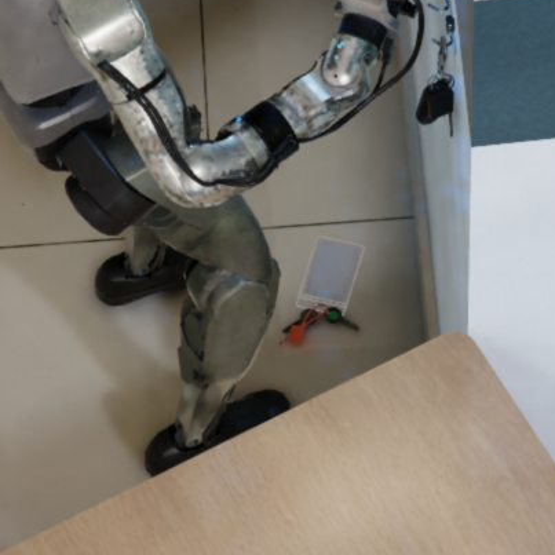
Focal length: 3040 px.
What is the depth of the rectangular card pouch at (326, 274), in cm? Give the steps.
Actual size ≈ 6.8 cm
Opposite edges: (307, 268), (353, 283)
Size in pixels = √((353 − 307)² + (283 − 268)²) = 48 px
Distance from the camera = focal length × actual size ÷ size in pixels = 3040 × 6.8 ÷ 48 = 430.7 cm
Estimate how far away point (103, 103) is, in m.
3.409
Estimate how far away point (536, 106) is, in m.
2.863
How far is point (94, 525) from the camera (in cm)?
308.0
